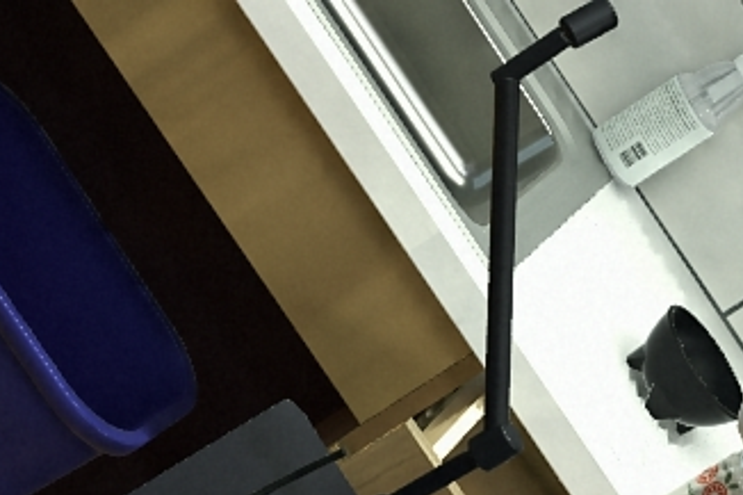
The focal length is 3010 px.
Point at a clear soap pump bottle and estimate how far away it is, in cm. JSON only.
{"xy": [687, 94], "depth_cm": 302.2}
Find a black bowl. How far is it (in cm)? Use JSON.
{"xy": [671, 375], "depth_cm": 271.8}
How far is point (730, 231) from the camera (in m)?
3.112
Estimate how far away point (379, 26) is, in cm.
298.5
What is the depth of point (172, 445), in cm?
307.5
